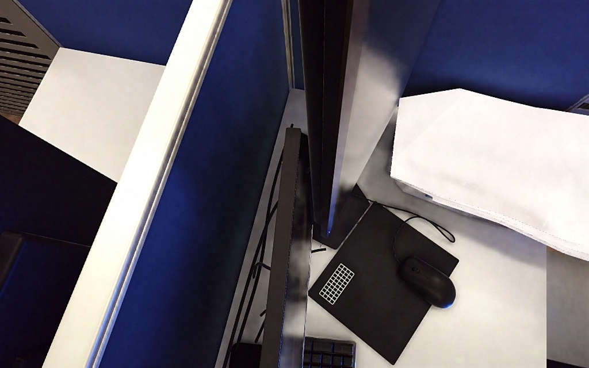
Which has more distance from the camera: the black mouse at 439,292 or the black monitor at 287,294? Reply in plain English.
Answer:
The black mouse lies farther out.
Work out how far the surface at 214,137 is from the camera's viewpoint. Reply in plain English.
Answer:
Around 39.3cm.
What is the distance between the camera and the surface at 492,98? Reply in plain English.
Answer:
I'd estimate 65.9cm.
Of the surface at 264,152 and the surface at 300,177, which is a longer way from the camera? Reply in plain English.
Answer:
I'd go with the surface at 264,152.
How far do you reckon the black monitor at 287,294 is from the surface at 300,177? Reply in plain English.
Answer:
That's roughly 8.8cm.
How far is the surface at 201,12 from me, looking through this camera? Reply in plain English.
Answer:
Somewhere near 33.3cm.
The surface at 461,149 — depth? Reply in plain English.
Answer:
Around 63.6cm.
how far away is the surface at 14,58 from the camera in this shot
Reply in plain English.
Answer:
Roughly 123.5cm.
